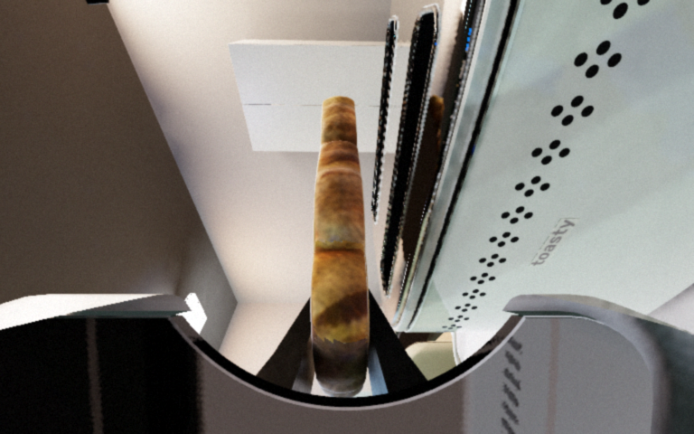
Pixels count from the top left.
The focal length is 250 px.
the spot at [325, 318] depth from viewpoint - 81 millimeters
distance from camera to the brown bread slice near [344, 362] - 85 millimeters
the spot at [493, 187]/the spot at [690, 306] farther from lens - the spot at [690, 306]
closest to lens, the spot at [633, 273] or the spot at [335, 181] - the spot at [335, 181]
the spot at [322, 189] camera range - 98 millimeters
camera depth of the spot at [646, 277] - 140 millimeters
